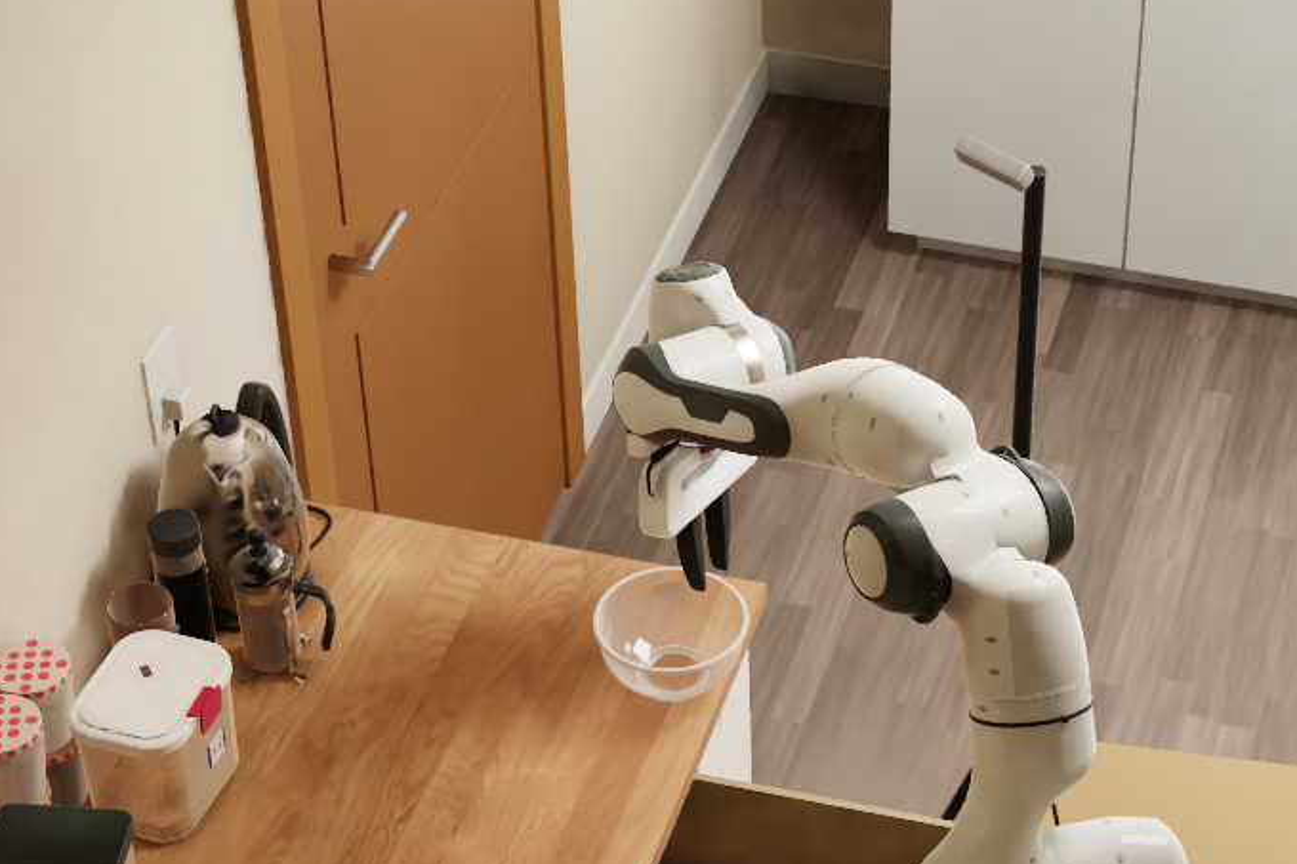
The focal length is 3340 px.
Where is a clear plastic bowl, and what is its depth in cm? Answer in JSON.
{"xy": [683, 653], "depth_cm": 352.1}
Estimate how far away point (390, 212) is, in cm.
411.1
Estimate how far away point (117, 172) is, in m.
3.325
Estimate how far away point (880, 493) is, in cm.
512.1
